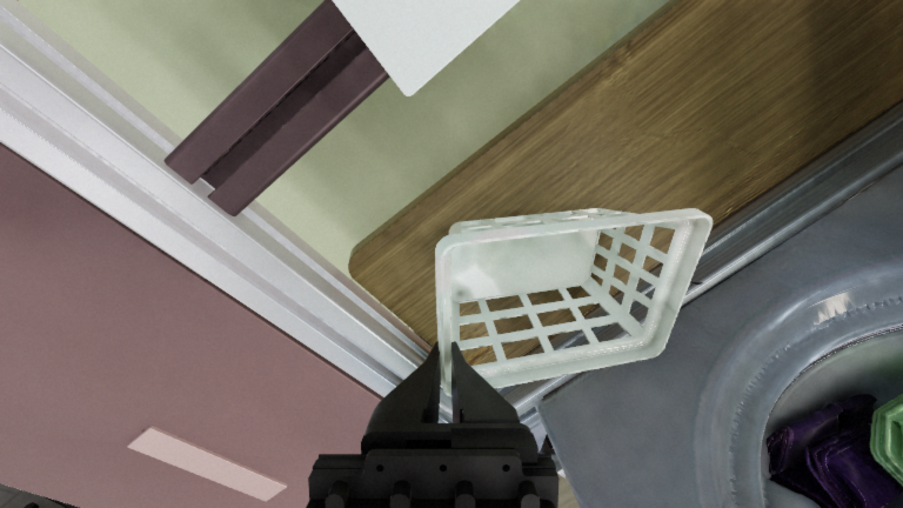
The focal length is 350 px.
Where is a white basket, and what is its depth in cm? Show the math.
Location: (536, 242)
Edges: (567, 211), (583, 371)
Size in pixels = sqrt((583 - 567)**2 + (371 - 211)**2) = 161 px
Actual size ~ 10.1 cm
Depth = focal length * actual size / size in pixels = 350 * 10.1 / 161 = 22.0 cm
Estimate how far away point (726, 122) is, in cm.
25.1
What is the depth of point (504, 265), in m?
0.246
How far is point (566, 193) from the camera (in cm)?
25.6
